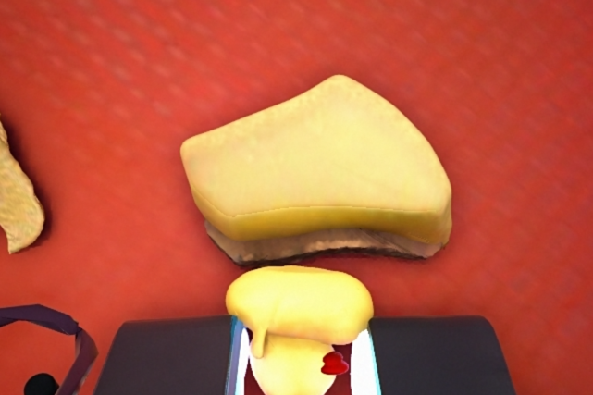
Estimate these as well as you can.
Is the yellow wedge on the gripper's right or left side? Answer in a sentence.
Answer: Pretty sure it's right.
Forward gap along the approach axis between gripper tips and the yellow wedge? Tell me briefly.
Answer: About 15 millimetres along the axis.
